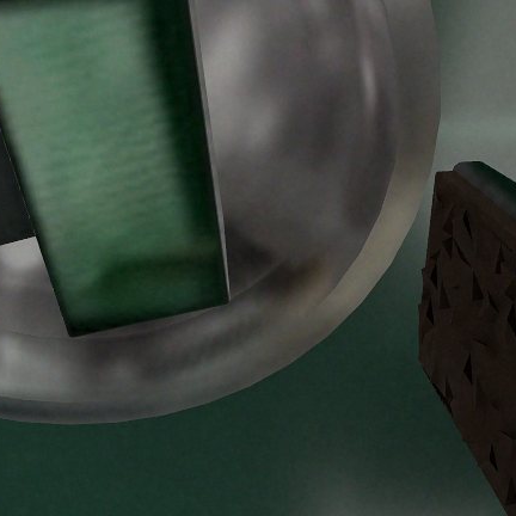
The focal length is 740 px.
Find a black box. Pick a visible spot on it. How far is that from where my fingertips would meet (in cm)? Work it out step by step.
Where the fingertips would meet: pixel (189, 279), depth ~ 9.0 cm
Black box: pixel (106, 194), depth ~ 17.2 cm
Ahead = object depth - fingertip depth = 17.2 - 9.0 = 8.2 cm
Right of the fingertips ~ -2.2 cm
Down from the fingertips ~ -1.8 cm
Straight-line distance = sqrt(ahead**2 + right**2 + down**2) = sqrt(8.2**2 + (-2.2)**2 + (-1.8)**2) = 8.7 cm
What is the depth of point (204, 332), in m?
0.233
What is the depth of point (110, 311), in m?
0.194
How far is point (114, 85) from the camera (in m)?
0.156
